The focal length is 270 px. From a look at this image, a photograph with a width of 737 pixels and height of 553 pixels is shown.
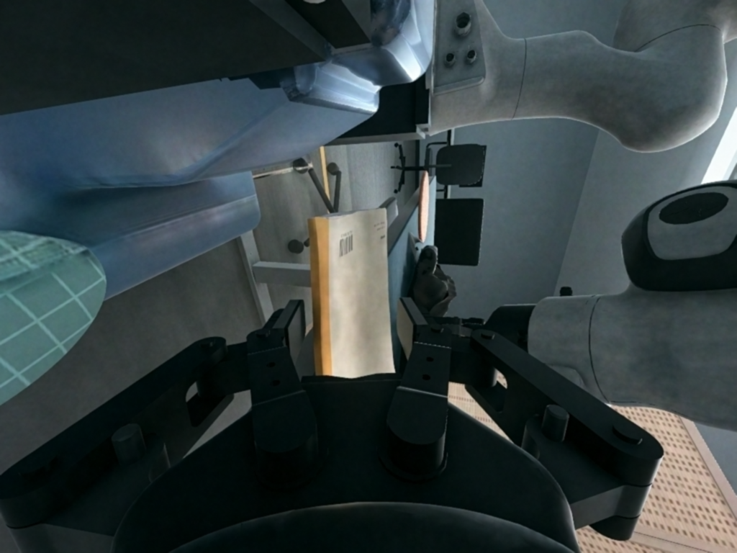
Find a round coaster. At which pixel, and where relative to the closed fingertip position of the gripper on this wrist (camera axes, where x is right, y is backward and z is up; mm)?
(422,198), offset (115, -388, 177)

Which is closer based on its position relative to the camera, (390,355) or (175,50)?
(175,50)

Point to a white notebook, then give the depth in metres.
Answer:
(335,250), 0.150 metres

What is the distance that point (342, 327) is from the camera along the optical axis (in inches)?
6.82

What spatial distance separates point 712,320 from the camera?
0.520 feet

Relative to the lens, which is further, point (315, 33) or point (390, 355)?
point (390, 355)

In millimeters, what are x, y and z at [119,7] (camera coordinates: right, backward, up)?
(-83, -91, 90)

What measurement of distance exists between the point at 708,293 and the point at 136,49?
337mm

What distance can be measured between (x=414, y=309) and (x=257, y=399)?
3.35 inches

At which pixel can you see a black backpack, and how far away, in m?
(422, 291), 0.408 m

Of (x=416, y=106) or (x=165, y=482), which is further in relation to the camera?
(x=416, y=106)

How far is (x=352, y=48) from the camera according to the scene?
209 millimetres

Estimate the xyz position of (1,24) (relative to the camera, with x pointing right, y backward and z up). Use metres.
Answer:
(-0.131, -0.098, 0.090)

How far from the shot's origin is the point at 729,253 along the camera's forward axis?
16.3cm

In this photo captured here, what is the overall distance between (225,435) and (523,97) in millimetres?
554

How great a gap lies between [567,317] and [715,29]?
1.528ft

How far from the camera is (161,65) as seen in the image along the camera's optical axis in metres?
0.141

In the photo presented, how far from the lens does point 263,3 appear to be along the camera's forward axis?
97 millimetres

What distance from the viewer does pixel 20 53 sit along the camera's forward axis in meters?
0.121

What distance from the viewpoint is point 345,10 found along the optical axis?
0.383 ft
